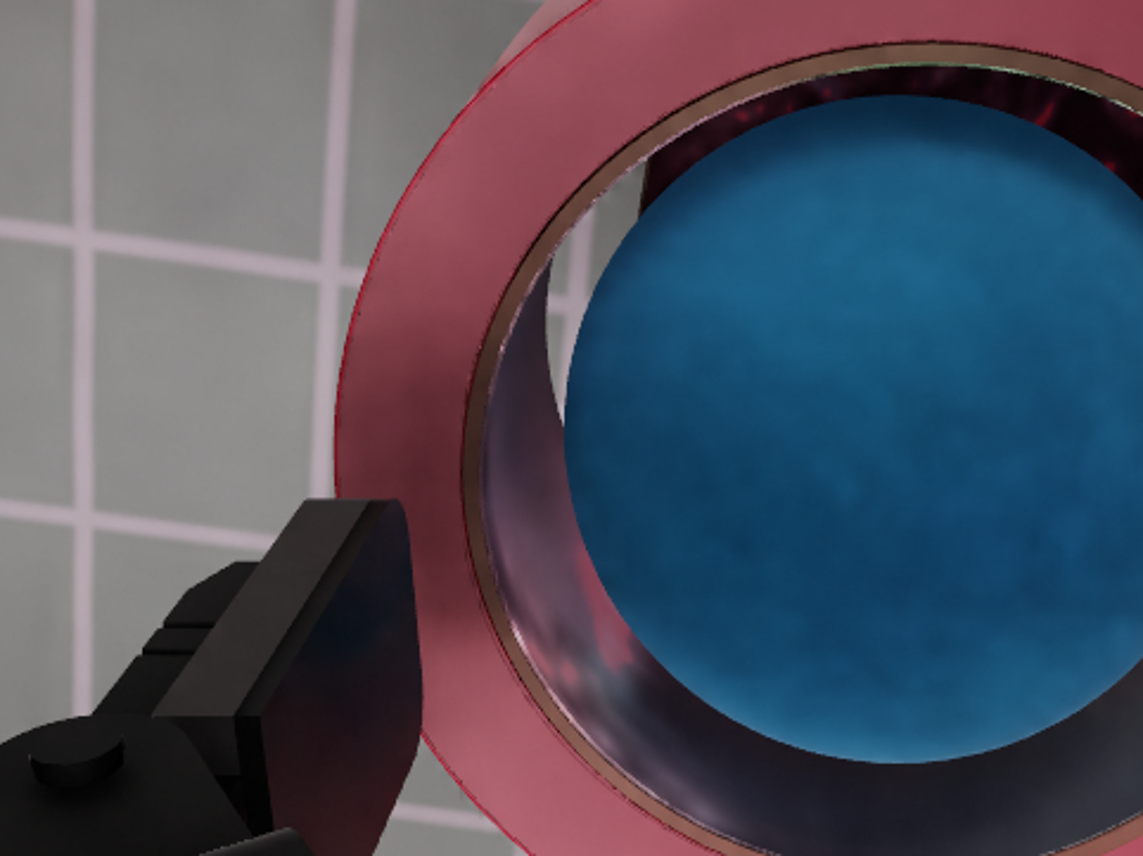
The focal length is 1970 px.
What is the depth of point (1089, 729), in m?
0.196
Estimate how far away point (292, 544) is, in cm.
14.1
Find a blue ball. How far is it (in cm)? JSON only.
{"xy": [895, 560], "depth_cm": 15.3}
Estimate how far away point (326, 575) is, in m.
0.136
